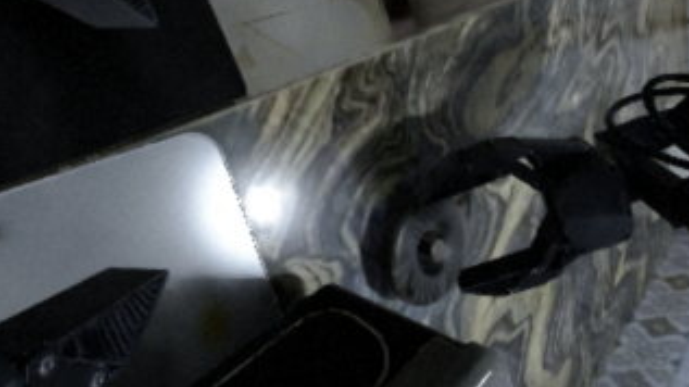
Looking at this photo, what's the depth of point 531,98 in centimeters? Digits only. 50.6
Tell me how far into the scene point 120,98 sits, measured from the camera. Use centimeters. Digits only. 77.8
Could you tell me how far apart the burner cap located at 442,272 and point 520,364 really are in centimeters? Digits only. 27.2
